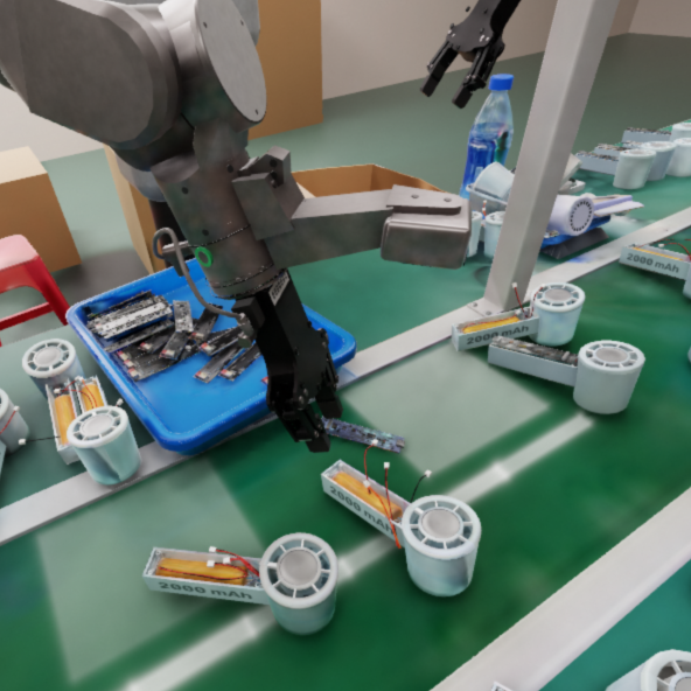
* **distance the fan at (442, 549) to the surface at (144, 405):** 326mm.
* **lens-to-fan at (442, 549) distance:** 350mm.
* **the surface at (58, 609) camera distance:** 357mm.
